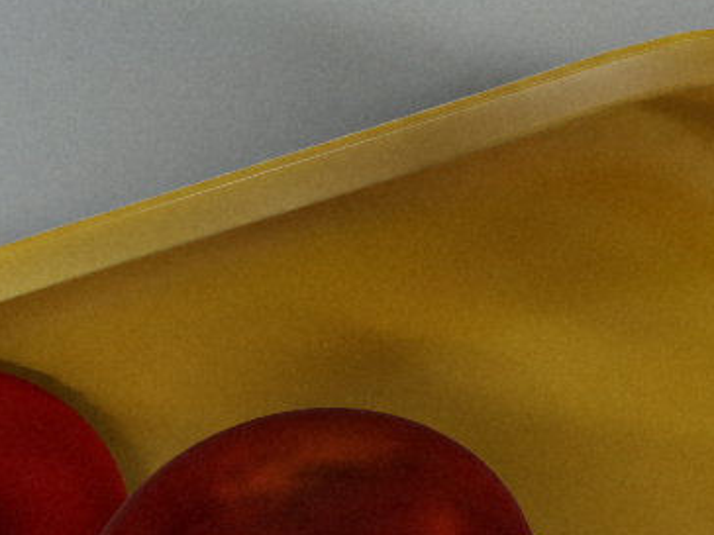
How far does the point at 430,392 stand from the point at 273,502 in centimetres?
7.6

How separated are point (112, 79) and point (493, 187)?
6.3 cm

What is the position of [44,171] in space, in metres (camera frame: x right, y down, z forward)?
(-0.051, -0.016, 0.152)

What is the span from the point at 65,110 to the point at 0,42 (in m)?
0.014

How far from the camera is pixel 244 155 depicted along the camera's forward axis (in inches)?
5.94

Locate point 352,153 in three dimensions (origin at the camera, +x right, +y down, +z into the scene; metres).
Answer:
(0.000, -0.010, 0.084)

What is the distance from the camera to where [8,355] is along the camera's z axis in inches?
6.23

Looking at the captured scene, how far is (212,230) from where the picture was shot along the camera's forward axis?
0.086m

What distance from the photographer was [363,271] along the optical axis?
0.154m

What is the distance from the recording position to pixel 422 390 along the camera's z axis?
160mm

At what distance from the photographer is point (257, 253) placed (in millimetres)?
153

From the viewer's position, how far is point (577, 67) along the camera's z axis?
0.269 feet

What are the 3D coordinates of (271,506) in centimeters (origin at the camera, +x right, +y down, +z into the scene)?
(-0.8, 2.2, 8.7)

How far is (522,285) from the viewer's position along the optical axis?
0.154 m

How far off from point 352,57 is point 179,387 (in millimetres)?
63

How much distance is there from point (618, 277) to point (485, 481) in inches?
2.79

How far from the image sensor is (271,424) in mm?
93
